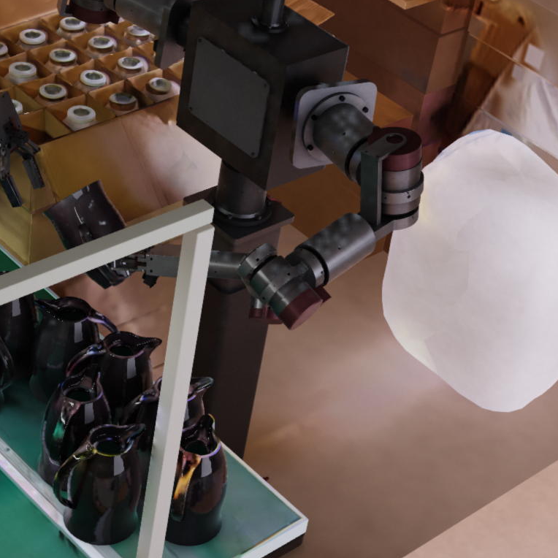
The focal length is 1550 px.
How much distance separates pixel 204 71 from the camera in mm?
2993

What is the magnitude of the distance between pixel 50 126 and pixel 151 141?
0.22 m

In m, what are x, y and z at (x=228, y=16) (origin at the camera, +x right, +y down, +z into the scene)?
(-0.095, -0.496, 2.935)

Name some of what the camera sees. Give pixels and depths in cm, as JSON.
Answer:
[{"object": "glossy dark jug", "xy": [94, 461], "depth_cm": 256.8}]

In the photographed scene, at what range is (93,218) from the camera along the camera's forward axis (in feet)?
9.65

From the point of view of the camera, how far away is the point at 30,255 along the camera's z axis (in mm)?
3332

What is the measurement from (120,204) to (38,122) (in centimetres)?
24.8

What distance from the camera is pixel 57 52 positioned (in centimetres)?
345.6

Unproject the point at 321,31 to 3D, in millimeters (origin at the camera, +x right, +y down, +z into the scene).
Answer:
(81, -469, 2942)

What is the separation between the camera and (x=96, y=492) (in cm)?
258.5

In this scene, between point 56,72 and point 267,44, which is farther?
point 56,72

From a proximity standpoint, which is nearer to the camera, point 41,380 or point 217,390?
point 41,380

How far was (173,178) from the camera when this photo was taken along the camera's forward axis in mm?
3334

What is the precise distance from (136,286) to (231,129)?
2.517 ft

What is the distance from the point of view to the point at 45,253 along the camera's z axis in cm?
336.2

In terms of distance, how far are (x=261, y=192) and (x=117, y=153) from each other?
34.3 cm

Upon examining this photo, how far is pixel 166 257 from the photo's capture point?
2.83m

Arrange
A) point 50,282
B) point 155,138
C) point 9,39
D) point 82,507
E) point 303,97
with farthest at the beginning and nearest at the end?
point 9,39 → point 155,138 → point 303,97 → point 82,507 → point 50,282
